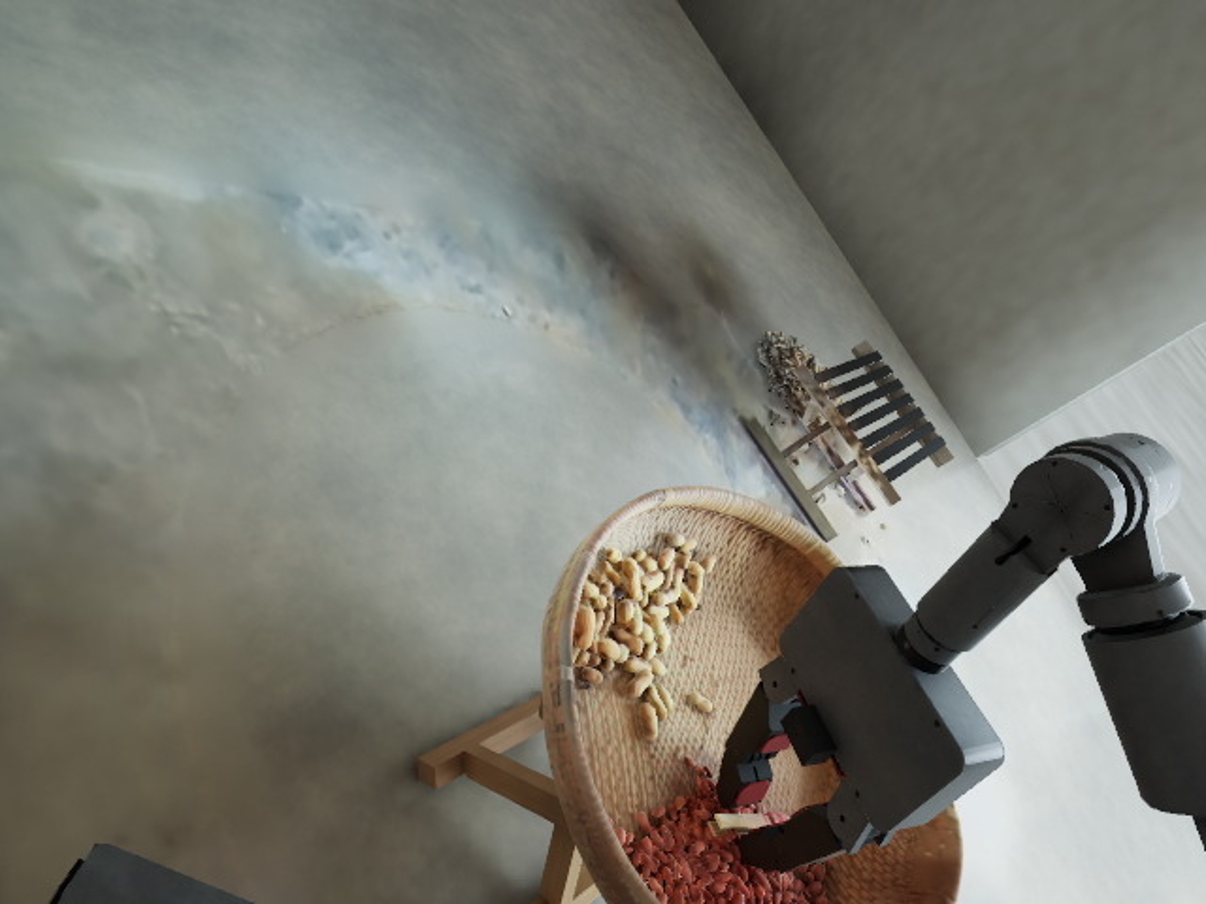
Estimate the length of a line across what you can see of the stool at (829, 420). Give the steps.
Real span ≈ 33.3 cm
Edges: (793, 371), (892, 505)
Span in the image = √((892 - 793)² + (505 - 371)²) = 167 px
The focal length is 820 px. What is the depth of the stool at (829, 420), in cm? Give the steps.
Depth = focal length · real span / span in the image = 820 · 33.3 / 167 = 163.5 cm
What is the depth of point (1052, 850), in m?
1.670
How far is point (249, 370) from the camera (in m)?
1.191
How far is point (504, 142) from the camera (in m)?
1.904
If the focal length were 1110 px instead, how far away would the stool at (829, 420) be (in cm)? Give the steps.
Depth = focal length · real span / span in the image = 1110 · 33.3 / 167 = 221.3 cm
